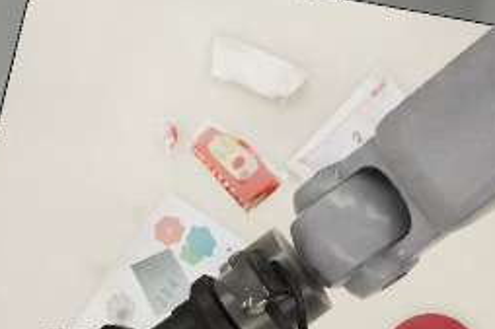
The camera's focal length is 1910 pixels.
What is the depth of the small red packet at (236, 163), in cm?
169.8
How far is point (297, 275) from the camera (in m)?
1.39
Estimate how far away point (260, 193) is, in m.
1.67
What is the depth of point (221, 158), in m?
1.68
